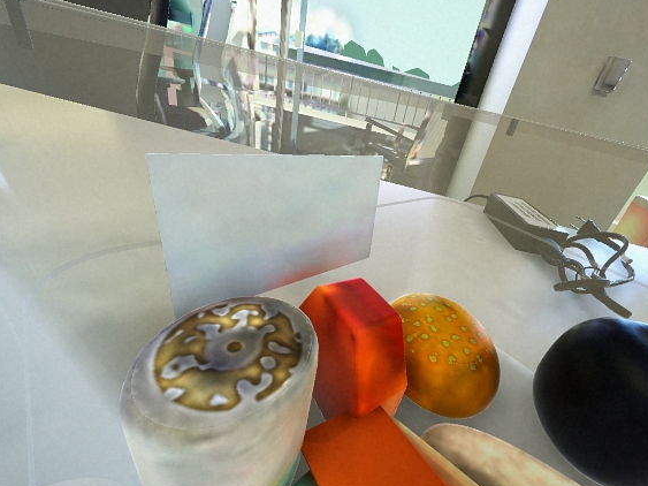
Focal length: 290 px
Looking through the camera, the point at (577, 349) is about 3.7 in away.
From the lens, the point at (274, 328) is about 2.9 in away.
For the point at (541, 412) versus the point at (170, 183), the deeper object is the point at (541, 412).
